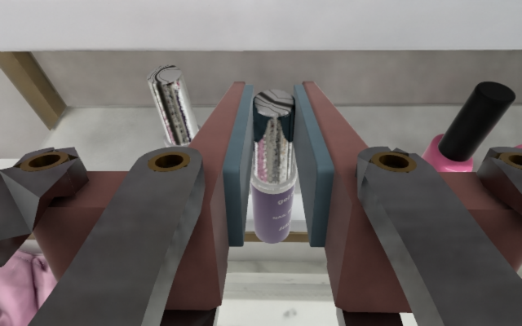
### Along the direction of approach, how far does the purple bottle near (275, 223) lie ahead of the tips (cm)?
0.7 cm

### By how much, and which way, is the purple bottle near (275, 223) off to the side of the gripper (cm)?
right: 0.2 cm

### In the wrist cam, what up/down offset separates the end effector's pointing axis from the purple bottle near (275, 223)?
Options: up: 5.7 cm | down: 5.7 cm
down: 5.7 cm

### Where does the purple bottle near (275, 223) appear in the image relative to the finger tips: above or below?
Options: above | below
below

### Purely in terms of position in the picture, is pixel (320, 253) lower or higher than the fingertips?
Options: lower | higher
lower

